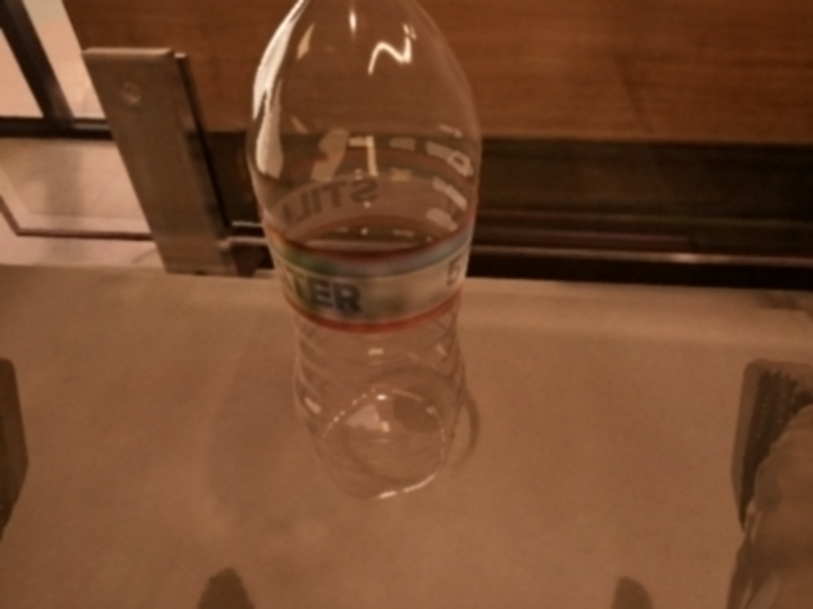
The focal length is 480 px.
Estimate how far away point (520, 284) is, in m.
0.42
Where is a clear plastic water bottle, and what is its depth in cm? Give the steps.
Pixel: (386, 348)
Edges: (269, 249), (469, 249)
Span in the image = 469 - 269 = 200 px
Actual span ~ 5.6 cm
Distance from the camera = focal length * actual span / span in the image = 480 * 5.6 / 200 = 13.4 cm
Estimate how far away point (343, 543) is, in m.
0.19
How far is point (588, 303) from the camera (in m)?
0.30
